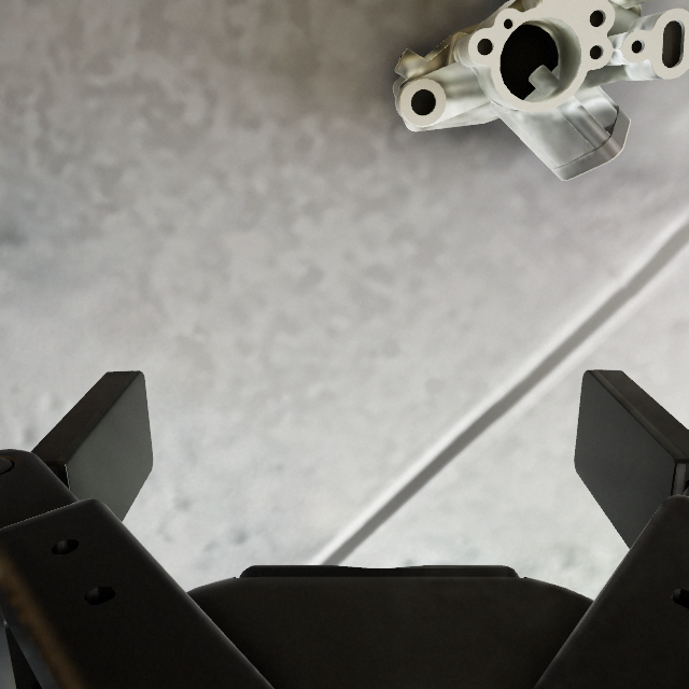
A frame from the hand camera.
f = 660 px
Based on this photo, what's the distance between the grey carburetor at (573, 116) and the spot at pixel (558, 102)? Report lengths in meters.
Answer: Approximately 0.017m.
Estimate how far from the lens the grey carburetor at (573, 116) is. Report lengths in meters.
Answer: Depth: 0.211m.
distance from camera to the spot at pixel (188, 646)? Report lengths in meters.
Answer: I'd estimate 0.050m.
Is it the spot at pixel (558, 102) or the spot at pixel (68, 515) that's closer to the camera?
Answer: The spot at pixel (68, 515), by the look of it.
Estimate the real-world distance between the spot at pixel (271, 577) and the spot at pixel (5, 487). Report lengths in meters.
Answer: The distance is about 0.036m.
